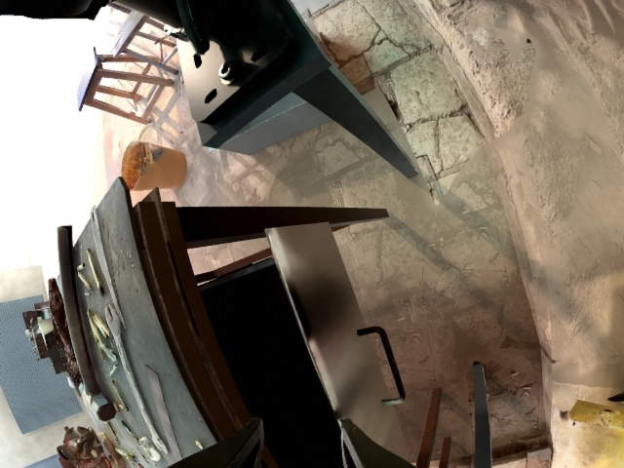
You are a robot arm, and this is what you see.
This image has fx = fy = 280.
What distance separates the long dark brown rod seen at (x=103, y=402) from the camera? 30.9 cm
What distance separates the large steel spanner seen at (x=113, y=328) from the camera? 23.9 cm
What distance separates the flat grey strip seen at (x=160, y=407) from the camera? 22.1 cm
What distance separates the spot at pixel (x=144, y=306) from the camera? 20.5 cm
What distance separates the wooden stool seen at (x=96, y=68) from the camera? 111.1 cm
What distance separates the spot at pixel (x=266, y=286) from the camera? 40.7 cm
